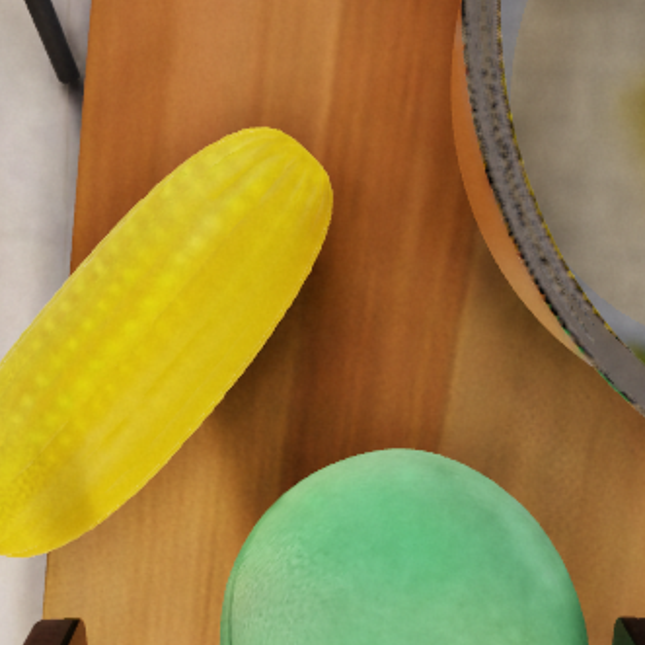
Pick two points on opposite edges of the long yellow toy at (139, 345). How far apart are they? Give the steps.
Actual size ≈ 3.3 cm
Edges: (64, 283), (214, 408)
Apparent size = √((214 − 64)² + (408 − 283)²) = 195 px
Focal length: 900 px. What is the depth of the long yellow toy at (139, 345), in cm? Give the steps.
Depth = focal length × actual size ÷ apparent size = 900 × 3.3 ÷ 195 = 15.2 cm
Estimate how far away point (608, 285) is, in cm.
17.1
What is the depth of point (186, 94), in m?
0.168
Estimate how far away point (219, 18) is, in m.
0.166
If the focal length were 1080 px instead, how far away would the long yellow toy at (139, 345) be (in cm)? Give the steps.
Depth = focal length × actual size ÷ apparent size = 1080 × 3.3 ÷ 195 = 18.3 cm
